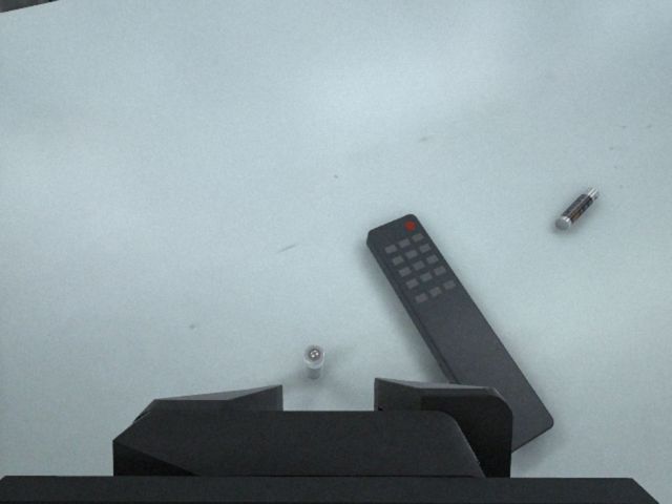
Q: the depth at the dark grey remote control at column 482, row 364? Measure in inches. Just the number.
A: 9.4
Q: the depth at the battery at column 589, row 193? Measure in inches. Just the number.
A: 12.1
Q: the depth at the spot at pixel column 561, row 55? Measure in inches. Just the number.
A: 15.6
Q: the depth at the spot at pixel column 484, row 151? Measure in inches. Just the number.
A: 13.1
